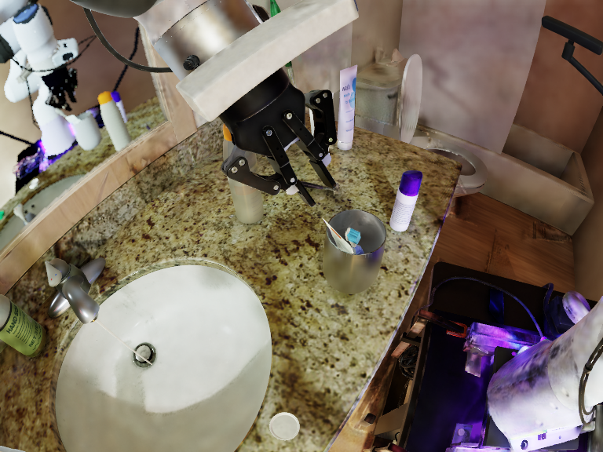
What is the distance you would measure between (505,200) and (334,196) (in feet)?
5.761

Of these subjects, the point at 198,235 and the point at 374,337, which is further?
the point at 198,235

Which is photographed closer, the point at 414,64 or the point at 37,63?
the point at 37,63

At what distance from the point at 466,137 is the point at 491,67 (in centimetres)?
49.6

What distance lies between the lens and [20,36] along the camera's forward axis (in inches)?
9.65

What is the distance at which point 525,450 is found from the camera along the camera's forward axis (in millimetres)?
281

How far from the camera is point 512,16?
3.417 feet

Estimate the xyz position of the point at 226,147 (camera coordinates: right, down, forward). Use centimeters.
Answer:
(-11.3, -11.7, 43.7)

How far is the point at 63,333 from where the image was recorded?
39.4 cm

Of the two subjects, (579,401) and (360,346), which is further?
(360,346)

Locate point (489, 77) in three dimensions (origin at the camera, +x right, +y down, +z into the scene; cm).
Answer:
(106.4, -84.2, 134.9)

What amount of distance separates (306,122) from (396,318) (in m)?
0.582

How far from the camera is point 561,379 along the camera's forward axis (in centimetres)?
22.5

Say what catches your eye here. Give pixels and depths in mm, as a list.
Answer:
- jar lid (288, 423): 320 mm
- tap (79, 301): 353 mm
- toilet lid (413, 83): 1341 mm
- green soap dispenser (12, 320): 305 mm

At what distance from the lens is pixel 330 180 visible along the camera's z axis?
0.330 m

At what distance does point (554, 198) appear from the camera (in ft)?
4.878

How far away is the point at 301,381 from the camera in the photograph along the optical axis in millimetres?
360

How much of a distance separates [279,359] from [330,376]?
0.241 ft
